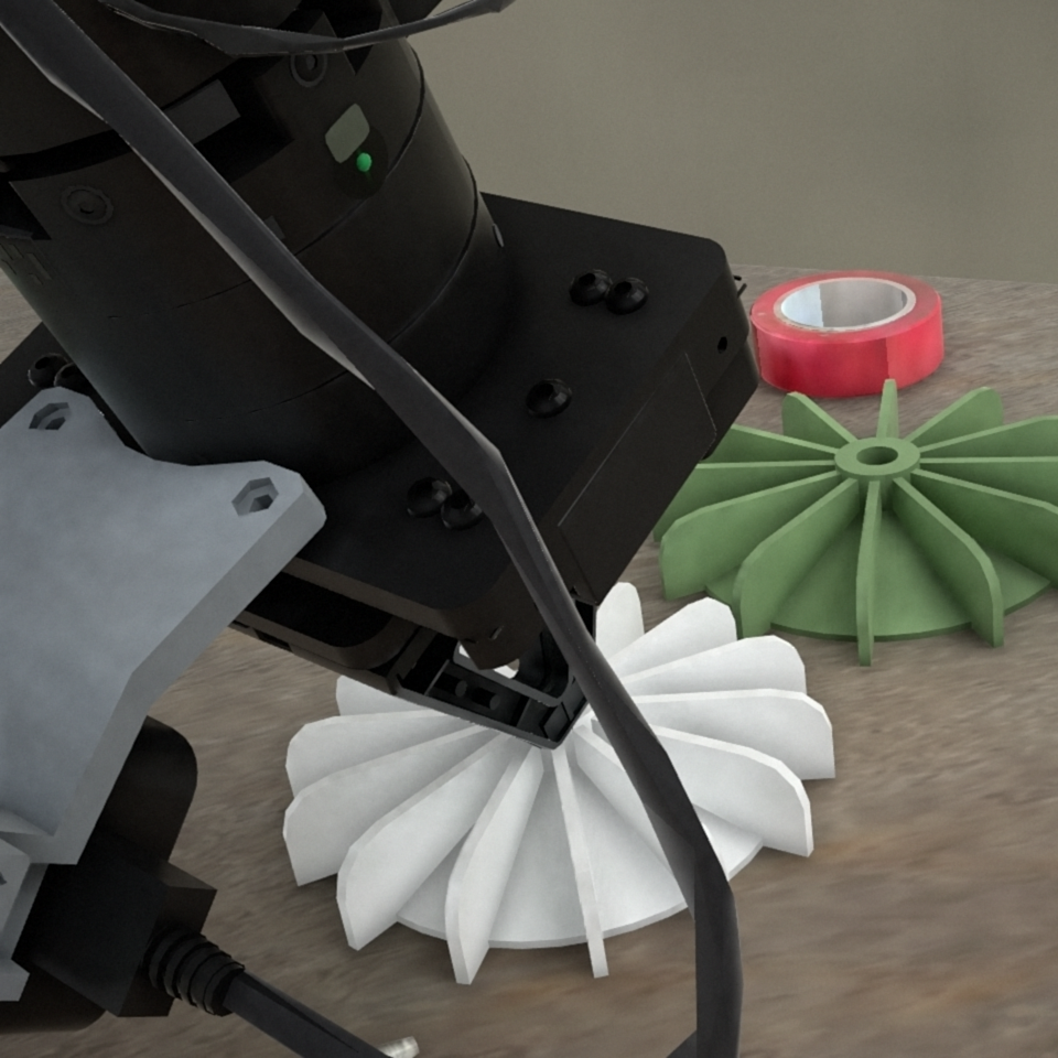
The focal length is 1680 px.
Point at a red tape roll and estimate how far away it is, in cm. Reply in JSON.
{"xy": [820, 349], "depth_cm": 47.0}
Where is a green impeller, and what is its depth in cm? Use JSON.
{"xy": [871, 533], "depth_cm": 36.5}
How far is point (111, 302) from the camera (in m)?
0.192
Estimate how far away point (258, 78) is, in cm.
17.9
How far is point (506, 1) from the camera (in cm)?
19.4
